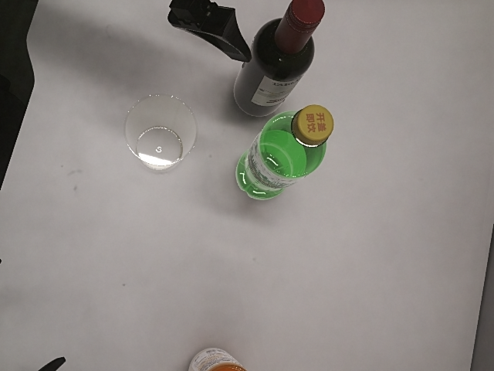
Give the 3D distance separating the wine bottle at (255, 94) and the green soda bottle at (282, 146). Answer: 15 centimetres
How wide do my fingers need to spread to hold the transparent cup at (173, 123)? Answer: 7 centimetres
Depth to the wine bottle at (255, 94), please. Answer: 65 centimetres
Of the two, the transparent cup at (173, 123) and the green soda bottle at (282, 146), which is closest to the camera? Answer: The green soda bottle
